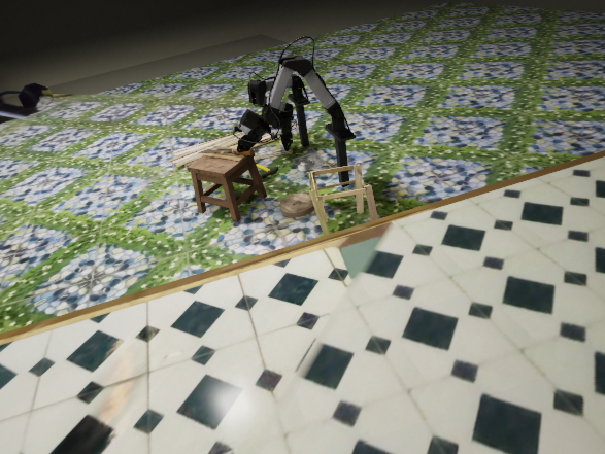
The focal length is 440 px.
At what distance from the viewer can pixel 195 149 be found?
2.968m

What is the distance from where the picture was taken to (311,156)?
2.615 m

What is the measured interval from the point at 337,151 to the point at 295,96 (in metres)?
0.615

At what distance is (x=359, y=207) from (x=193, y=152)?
135.8cm

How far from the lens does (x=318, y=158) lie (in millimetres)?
2619

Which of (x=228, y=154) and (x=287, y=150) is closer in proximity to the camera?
(x=228, y=154)

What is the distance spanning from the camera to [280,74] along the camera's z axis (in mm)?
1892

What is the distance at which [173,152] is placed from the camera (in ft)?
9.901

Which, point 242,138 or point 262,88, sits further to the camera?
point 262,88

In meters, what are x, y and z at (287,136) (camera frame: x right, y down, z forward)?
(-0.094, -0.549, 2.650)

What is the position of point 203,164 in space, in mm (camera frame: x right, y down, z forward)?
(-486, -309, 2148)

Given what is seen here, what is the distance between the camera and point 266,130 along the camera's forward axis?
1.985 m

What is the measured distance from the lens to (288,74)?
189.8 centimetres

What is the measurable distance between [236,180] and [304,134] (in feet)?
2.093

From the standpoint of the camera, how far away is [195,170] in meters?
2.127

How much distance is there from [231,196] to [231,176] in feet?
0.307

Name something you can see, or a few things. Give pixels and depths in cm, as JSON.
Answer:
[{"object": "brown stool", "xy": [215, 174], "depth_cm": 206.1}, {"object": "round chopping block", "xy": [296, 209], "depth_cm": 212.0}]

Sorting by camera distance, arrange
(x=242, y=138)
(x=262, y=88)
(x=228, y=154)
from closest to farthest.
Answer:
1. (x=242, y=138)
2. (x=228, y=154)
3. (x=262, y=88)
